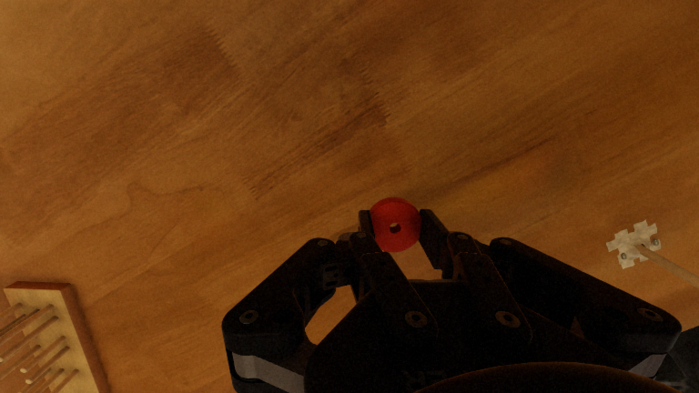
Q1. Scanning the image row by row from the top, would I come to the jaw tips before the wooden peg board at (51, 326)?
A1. yes

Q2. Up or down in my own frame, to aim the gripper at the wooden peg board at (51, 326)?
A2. down

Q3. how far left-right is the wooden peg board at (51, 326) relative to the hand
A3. left 32.7 centimetres

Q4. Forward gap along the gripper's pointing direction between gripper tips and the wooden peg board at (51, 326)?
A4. around 4.9 centimetres

